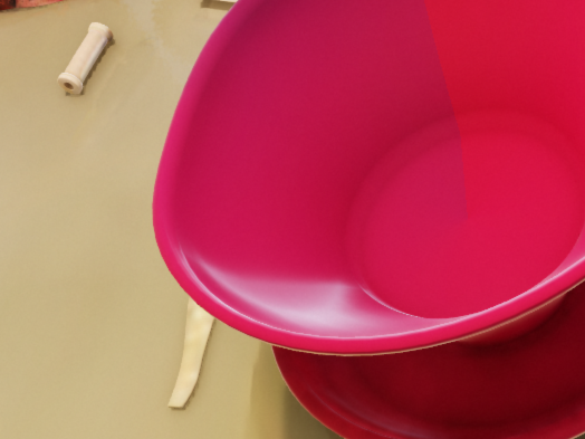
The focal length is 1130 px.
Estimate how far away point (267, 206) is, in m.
0.589
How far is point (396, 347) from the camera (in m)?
0.452
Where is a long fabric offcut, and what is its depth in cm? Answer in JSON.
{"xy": [195, 339], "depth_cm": 70.2}
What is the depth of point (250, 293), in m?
0.537
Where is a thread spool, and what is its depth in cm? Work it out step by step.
Position in the image: (75, 80)
Opposite edges: (65, 90), (105, 25)
Apparent size = √((105 − 65)² + (90 − 25)²) = 76 px
Actual size ≈ 6.1 cm
Distance = focal length × actual size / apparent size = 1130 × 6.1 / 76 = 90.7 cm
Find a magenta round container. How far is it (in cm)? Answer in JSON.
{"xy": [424, 172], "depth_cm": 62.9}
